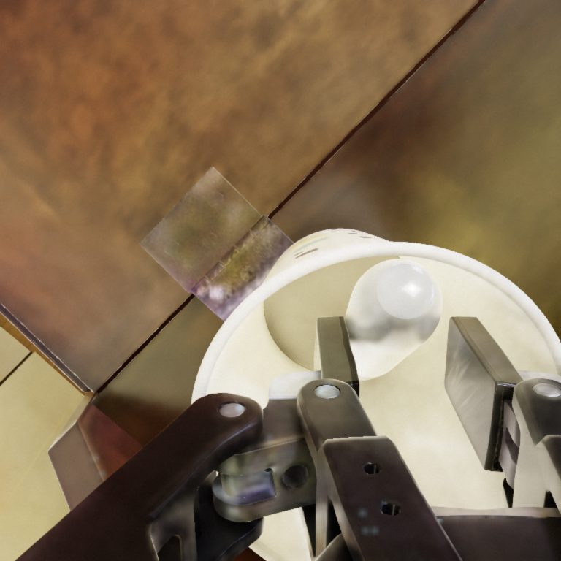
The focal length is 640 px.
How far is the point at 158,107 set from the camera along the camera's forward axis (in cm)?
24.4

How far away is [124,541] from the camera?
8.6cm

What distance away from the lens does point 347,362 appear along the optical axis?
14.0 cm

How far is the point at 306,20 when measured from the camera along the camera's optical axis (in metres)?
0.234

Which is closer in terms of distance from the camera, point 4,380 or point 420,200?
point 420,200

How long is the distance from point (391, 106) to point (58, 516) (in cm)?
82.2

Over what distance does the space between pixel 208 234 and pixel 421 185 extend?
0.084m

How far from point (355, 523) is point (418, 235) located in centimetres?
17.9

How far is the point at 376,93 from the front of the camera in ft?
0.776

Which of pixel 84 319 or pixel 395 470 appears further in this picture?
pixel 84 319

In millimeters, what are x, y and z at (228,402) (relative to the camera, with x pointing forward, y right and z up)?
(120, -10, -23)

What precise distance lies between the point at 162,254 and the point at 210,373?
0.117 metres

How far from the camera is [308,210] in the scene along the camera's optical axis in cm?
24.6

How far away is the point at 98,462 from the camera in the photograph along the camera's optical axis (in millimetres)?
239

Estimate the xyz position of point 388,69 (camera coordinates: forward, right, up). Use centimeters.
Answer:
(23.5, 4.0, 7.7)

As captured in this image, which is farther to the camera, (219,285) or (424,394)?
(219,285)

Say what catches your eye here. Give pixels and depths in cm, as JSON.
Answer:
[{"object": "white rounded knob", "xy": [398, 304], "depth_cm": 12.3}]

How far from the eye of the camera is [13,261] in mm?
258
